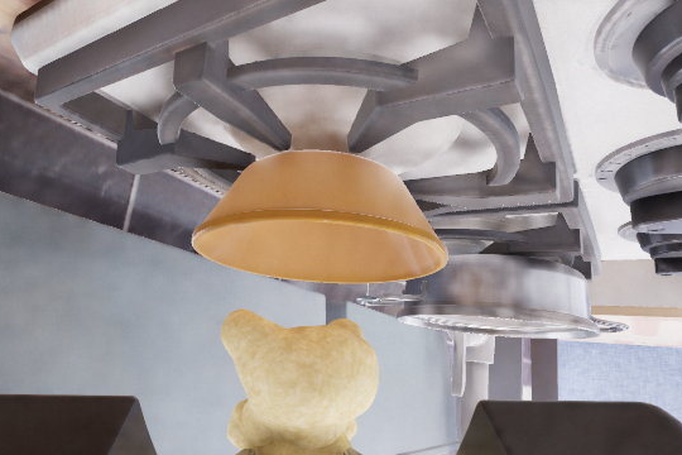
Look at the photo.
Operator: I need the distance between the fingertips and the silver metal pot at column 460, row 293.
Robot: 109mm
